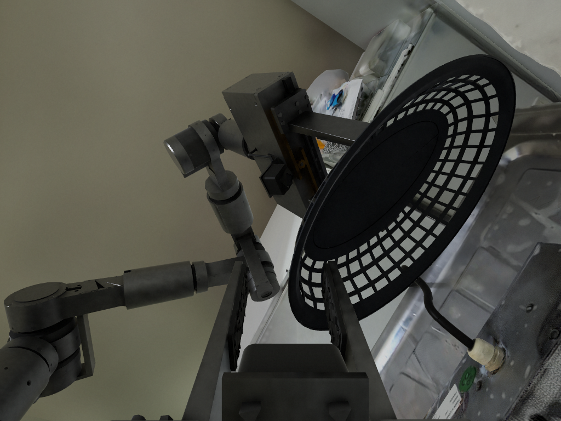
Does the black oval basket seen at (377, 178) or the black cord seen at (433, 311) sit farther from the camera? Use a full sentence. Measured from the camera, the farther of the black oval basket seen at (377, 178) and the black cord seen at (433, 311) is the black cord.
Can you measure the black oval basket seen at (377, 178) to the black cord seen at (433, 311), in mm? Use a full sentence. The black oval basket seen at (377, 178) and the black cord seen at (433, 311) sit about 174 mm from each other.
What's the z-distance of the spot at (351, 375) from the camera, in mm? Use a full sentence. Relative to the camera, the spot at (351, 375) sits at a depth of 54 mm.
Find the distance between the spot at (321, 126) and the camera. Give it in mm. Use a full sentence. The z-distance from the camera to the spot at (321, 126) is 238 mm.
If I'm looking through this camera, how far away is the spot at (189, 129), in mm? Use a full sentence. From where the picture was taken, the spot at (189, 129) is about 446 mm away.
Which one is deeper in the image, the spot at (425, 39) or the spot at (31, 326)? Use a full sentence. As for the spot at (31, 326) and the spot at (425, 39), the farther away is the spot at (425, 39).
